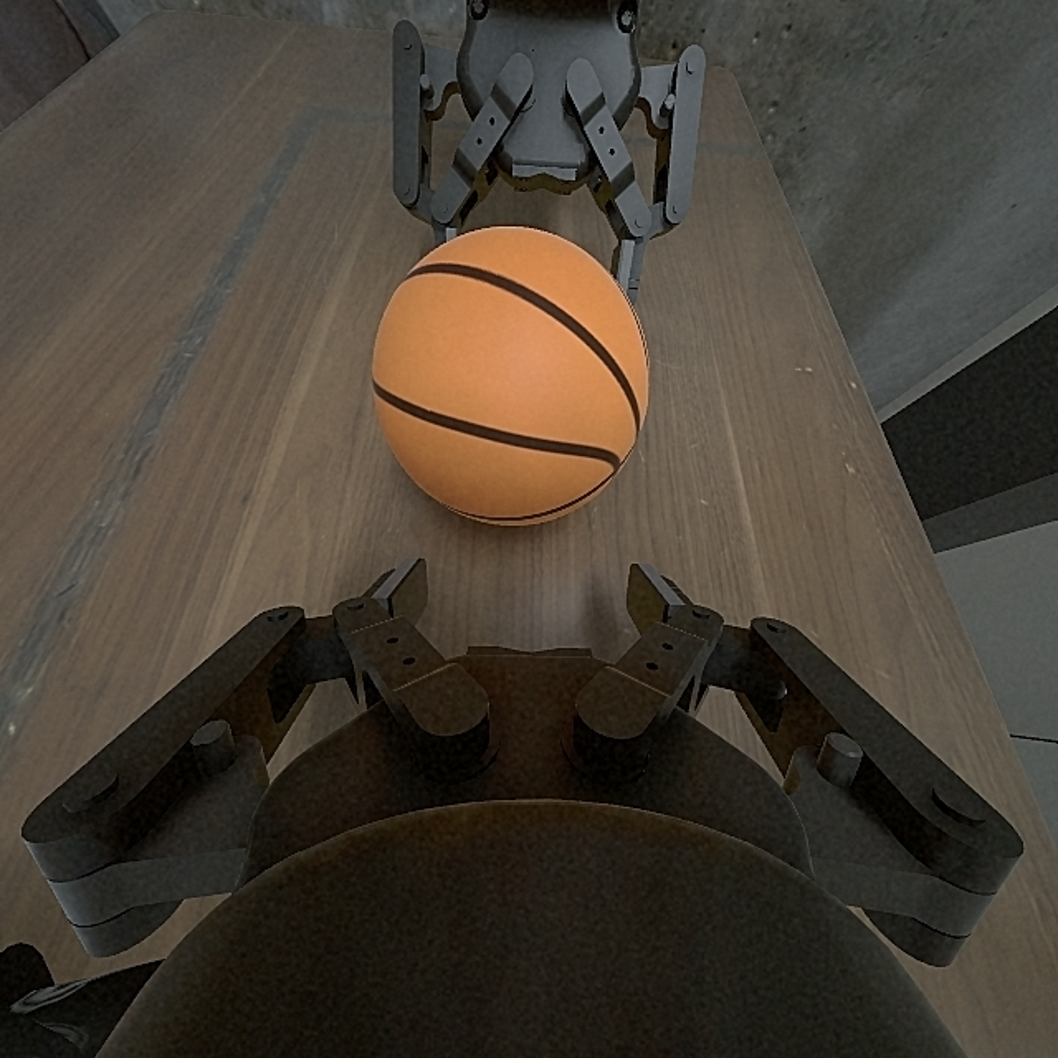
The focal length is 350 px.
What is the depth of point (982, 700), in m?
0.176
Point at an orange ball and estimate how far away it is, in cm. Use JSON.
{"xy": [519, 397], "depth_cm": 10.4}
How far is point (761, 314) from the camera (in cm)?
27.8
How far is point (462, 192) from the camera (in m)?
0.173
